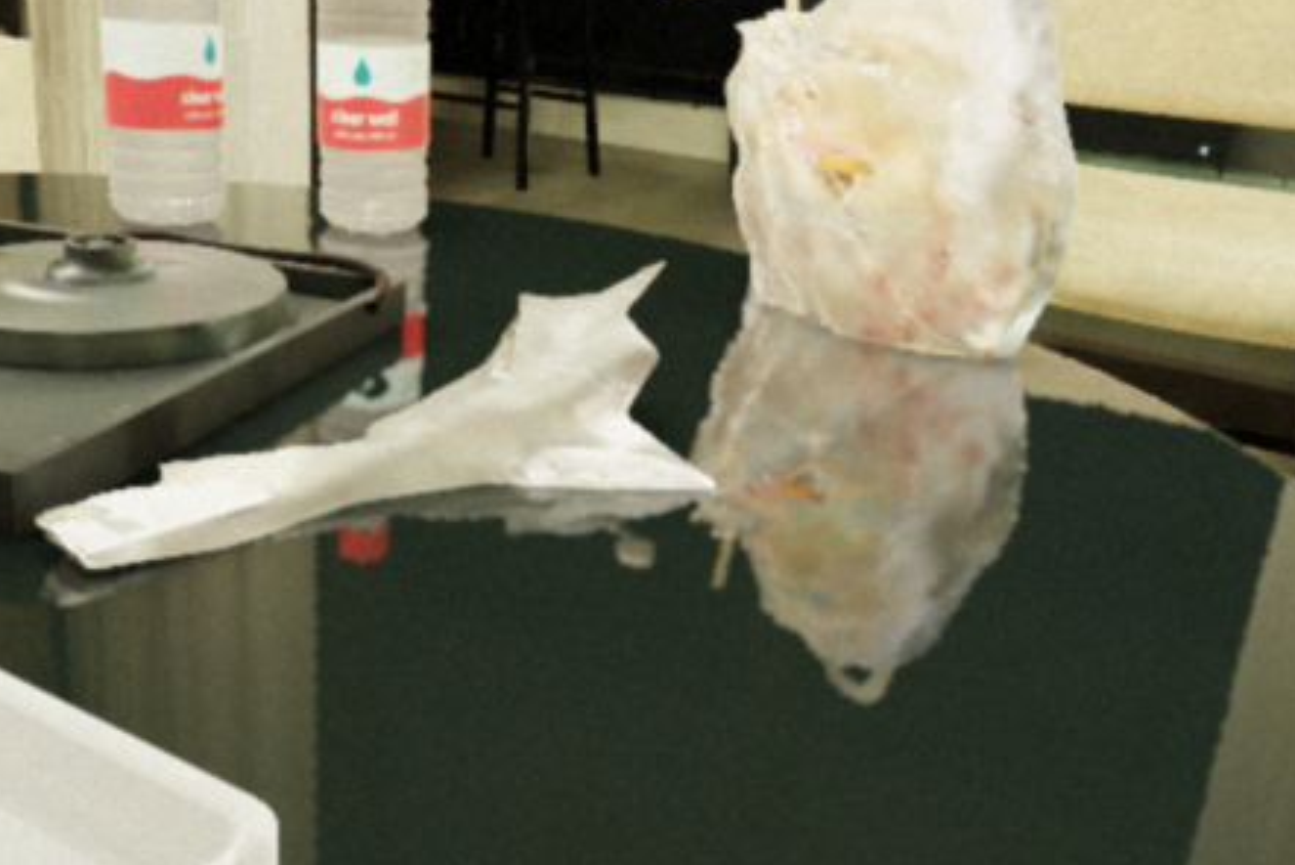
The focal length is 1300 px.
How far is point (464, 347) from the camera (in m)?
0.54
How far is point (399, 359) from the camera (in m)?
0.52
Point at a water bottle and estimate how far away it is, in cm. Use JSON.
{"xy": [171, 162], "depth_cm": 68.8}
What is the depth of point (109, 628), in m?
0.30
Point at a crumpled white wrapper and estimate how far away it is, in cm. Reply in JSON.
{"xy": [546, 391], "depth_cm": 42.7}
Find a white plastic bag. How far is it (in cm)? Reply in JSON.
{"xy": [933, 174], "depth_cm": 54.1}
